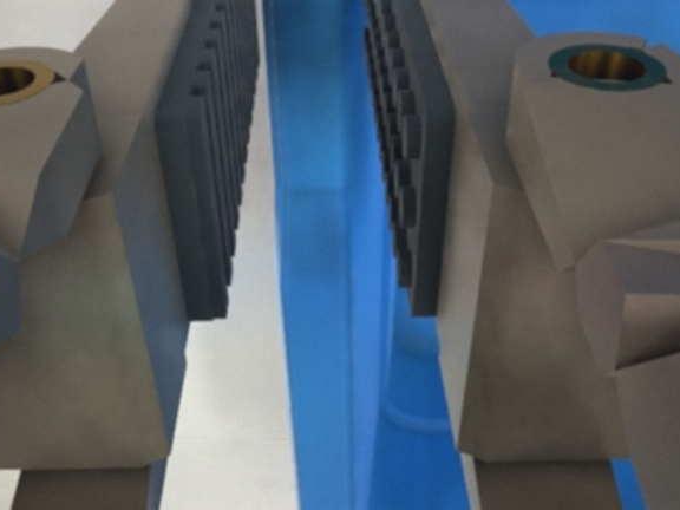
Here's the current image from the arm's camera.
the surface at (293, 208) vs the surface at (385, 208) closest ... The surface at (293, 208)
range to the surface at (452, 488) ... 20.4 centimetres
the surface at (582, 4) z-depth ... 17.0 centimetres
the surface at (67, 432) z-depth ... 5.0 centimetres
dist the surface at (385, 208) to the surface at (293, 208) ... 5.4 centimetres
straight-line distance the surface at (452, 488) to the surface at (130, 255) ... 17.7 centimetres
